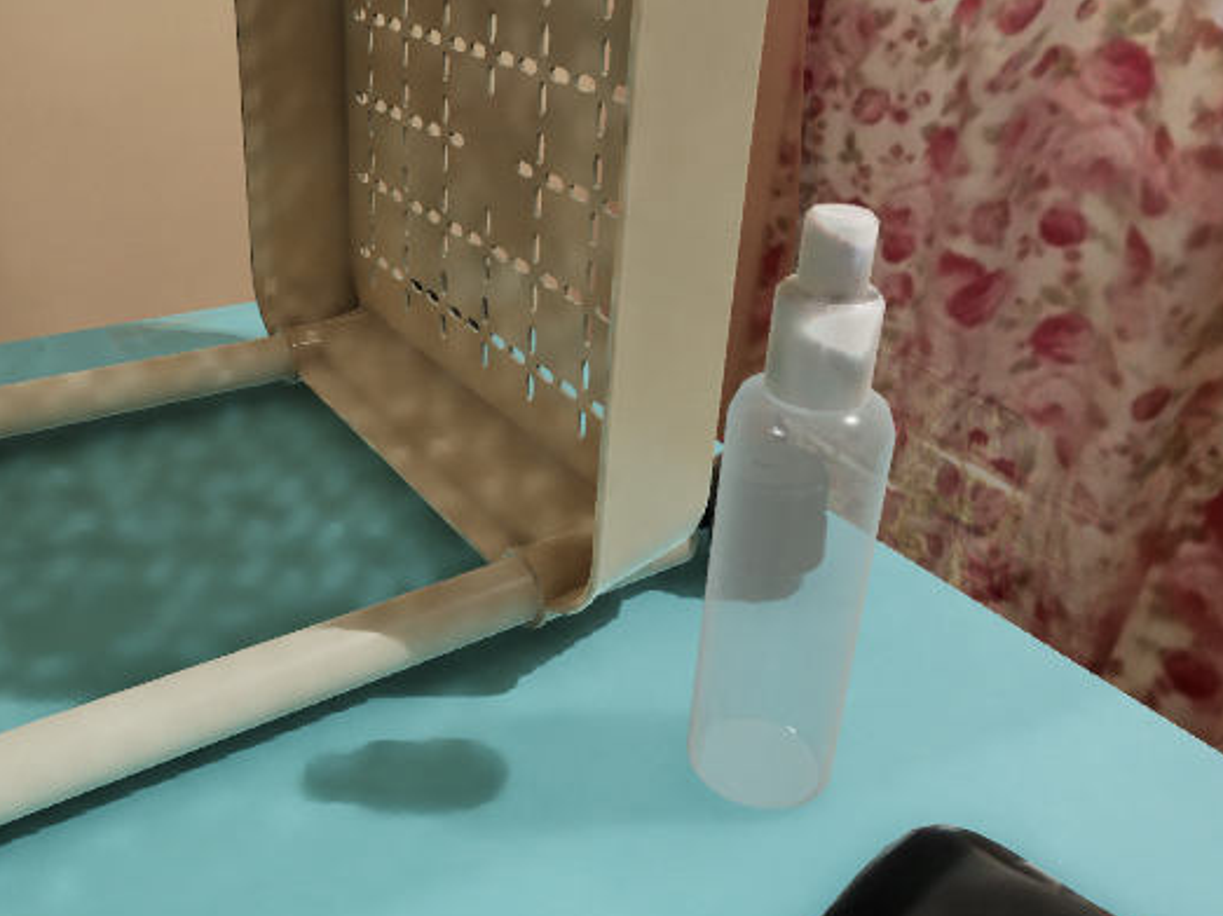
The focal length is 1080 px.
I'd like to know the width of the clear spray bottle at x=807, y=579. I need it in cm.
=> about 3.6 cm
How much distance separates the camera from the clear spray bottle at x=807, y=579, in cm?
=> about 23.6 cm
